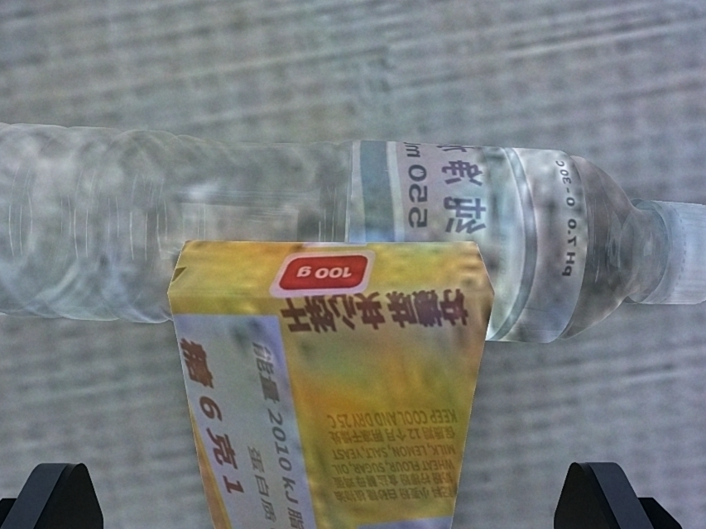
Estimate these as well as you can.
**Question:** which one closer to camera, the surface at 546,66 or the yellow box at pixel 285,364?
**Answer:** the yellow box at pixel 285,364

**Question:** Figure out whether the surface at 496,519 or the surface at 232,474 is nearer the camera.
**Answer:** the surface at 232,474

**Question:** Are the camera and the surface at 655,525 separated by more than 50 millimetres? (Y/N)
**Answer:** Y

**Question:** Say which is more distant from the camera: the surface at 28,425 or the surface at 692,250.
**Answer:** the surface at 28,425

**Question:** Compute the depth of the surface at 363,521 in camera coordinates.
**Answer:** 168 millimetres

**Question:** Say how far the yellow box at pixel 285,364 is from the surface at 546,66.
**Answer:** 137 millimetres

